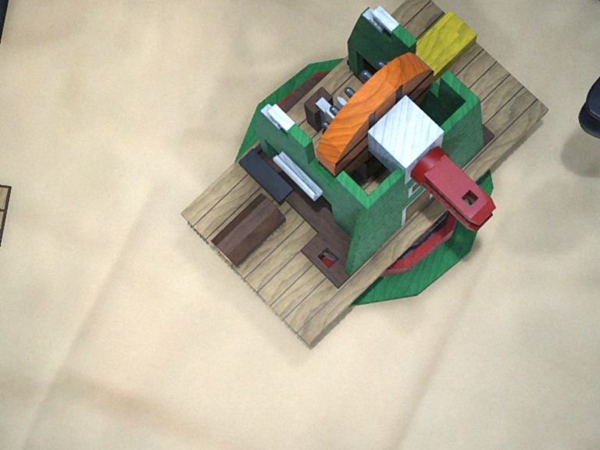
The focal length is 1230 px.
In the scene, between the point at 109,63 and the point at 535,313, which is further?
the point at 109,63

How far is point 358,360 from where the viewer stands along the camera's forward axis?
32.30 inches

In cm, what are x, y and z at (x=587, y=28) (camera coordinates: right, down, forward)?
(20.0, -13.7, 85.8)

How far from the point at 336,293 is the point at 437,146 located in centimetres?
15.7

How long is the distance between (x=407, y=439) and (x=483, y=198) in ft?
0.753

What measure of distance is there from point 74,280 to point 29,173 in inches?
3.31

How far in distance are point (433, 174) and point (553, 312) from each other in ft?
0.713

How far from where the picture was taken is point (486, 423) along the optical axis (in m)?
0.807

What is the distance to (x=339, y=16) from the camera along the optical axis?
87.2 cm

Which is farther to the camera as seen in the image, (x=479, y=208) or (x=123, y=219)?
(x=123, y=219)

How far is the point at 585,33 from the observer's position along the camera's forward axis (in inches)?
33.76

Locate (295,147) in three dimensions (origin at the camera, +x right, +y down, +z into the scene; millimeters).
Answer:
(-2, -42, 671)

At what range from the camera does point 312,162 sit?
0.684 meters

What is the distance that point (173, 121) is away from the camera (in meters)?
0.864

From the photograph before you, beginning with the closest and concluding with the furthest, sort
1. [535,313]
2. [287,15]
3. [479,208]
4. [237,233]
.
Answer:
1. [479,208]
2. [237,233]
3. [535,313]
4. [287,15]

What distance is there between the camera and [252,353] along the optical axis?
82.6cm

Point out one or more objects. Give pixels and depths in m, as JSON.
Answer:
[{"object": "mill tower", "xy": [360, 216], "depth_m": 0.659}]

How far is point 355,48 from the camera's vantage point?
74.7 centimetres
